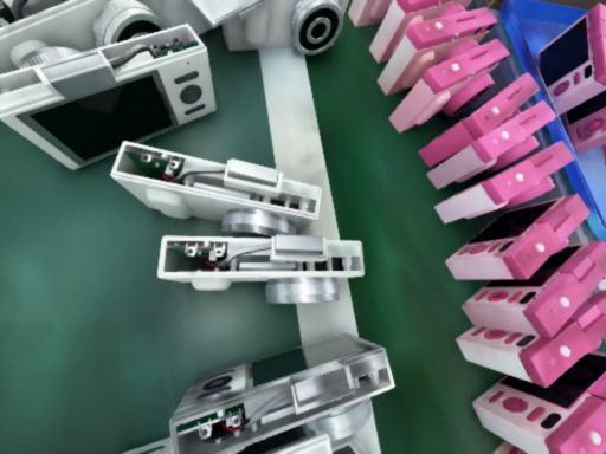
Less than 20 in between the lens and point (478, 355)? yes
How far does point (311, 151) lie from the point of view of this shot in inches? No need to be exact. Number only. 9
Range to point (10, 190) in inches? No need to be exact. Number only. 6
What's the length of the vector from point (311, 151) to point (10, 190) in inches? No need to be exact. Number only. 9
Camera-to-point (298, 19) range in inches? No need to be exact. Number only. 8
